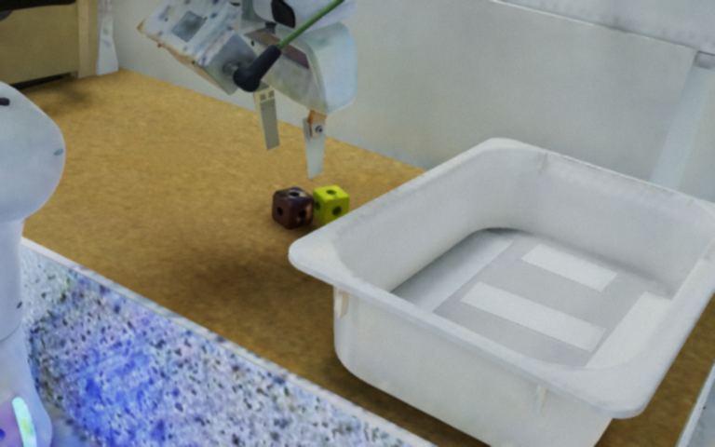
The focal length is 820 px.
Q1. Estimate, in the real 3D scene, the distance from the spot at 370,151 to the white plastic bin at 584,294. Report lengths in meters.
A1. 0.410 m

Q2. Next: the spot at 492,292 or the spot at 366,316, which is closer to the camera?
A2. the spot at 366,316

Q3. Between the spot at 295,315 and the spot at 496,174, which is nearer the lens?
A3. the spot at 295,315

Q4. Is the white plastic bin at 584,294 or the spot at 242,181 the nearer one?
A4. the white plastic bin at 584,294

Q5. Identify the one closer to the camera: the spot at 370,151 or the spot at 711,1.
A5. the spot at 711,1

